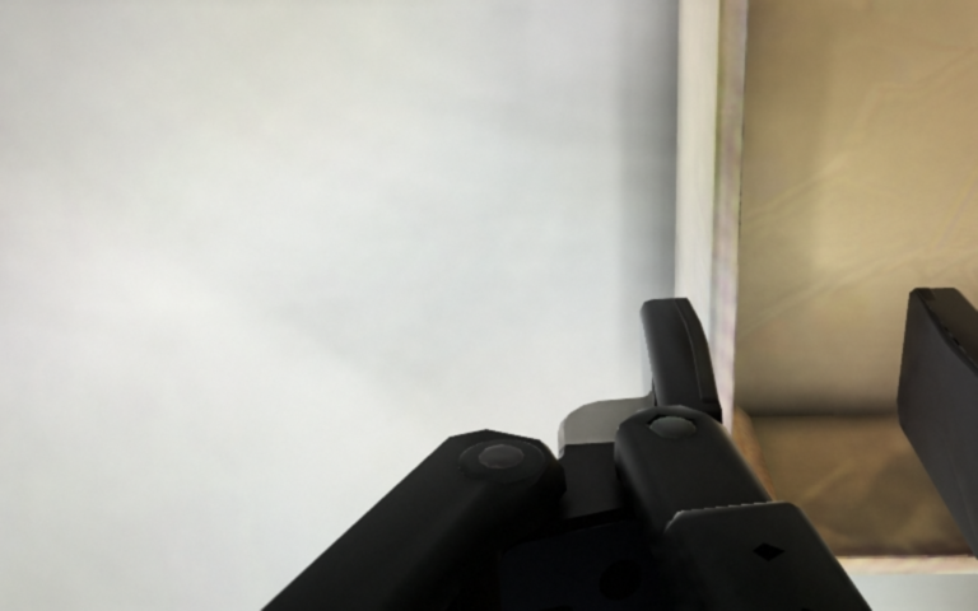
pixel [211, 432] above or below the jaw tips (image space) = Below
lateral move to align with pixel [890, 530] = Right by 3.4 cm
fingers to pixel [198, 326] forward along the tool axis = 9.9 cm
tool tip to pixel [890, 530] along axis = 4.7 cm
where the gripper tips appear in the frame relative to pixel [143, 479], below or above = Above
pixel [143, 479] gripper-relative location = Left by 13.8 cm, then down by 8.5 cm, then forward by 9.9 cm
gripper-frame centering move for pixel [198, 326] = Left by 11.9 cm, then down by 4.1 cm
